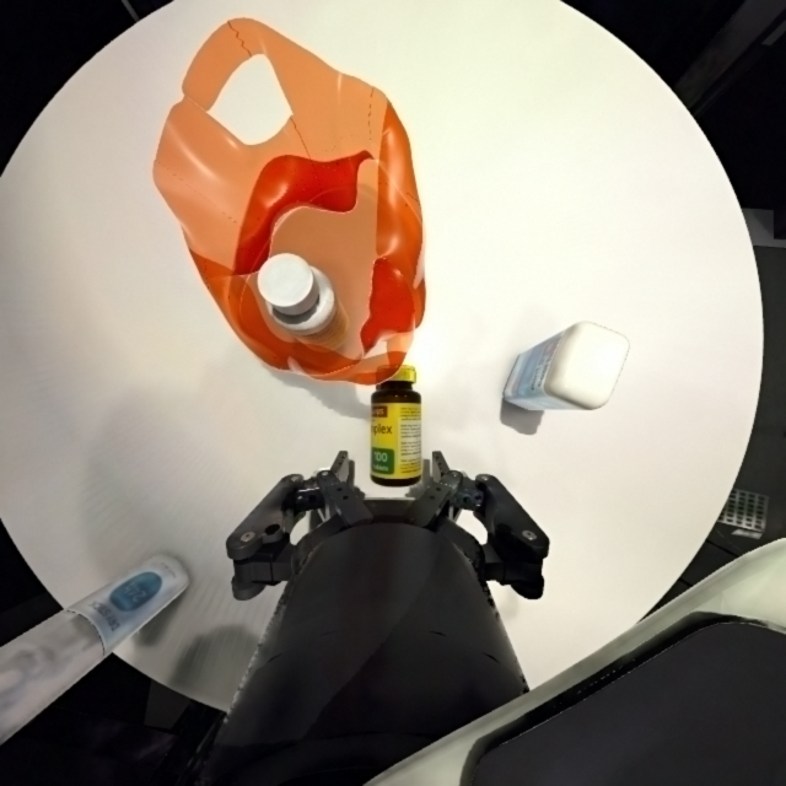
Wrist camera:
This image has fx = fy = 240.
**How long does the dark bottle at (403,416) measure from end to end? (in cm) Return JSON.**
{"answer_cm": 9}

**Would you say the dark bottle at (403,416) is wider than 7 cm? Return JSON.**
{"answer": false}

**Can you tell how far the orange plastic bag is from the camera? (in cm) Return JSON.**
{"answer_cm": 22}

